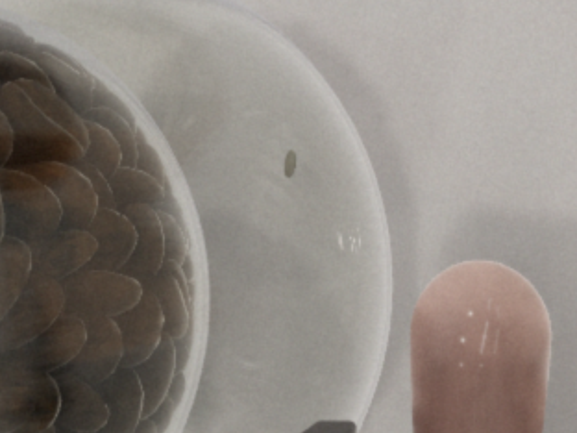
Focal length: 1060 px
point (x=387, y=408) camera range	16.4 cm
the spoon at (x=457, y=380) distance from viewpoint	8.7 cm
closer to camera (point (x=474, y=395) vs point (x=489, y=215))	point (x=474, y=395)
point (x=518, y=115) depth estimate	14.5 cm
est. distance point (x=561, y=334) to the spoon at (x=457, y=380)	5.9 cm
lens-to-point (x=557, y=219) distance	14.1 cm
